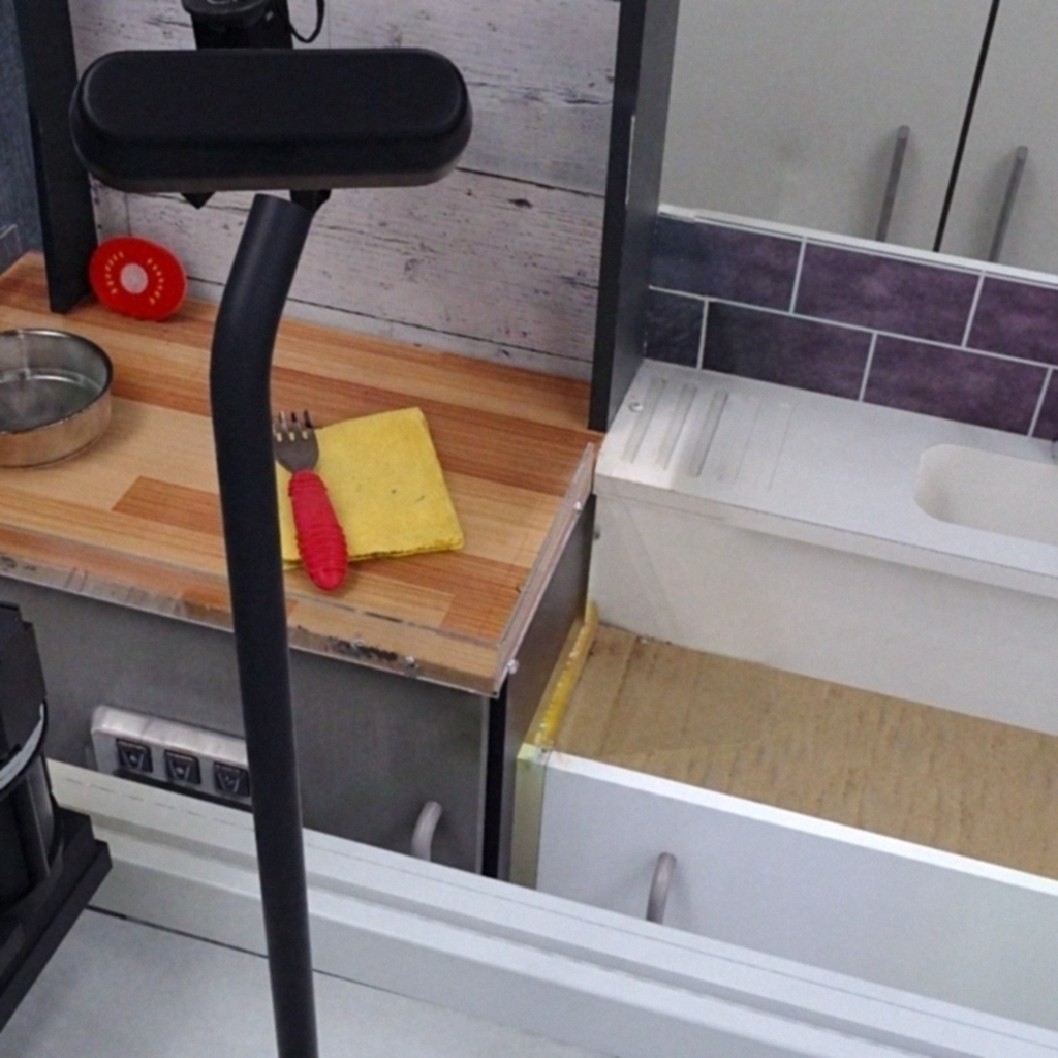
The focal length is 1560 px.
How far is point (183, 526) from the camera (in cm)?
80.0
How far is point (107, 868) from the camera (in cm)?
63.5
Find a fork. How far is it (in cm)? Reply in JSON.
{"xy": [323, 571], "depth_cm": 75.9}
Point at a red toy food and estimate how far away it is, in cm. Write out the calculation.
Location: (120, 265)
Opposite edges: (91, 262), (184, 293)
Size in the image = sqrt((184 - 91)**2 + (293 - 262)**2) = 98 px
Real size ~ 6.1 cm
Distance from the camera = focal length * real size / size in the image = 1560 * 6.1 / 98 = 97.1 cm
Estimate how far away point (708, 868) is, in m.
0.860
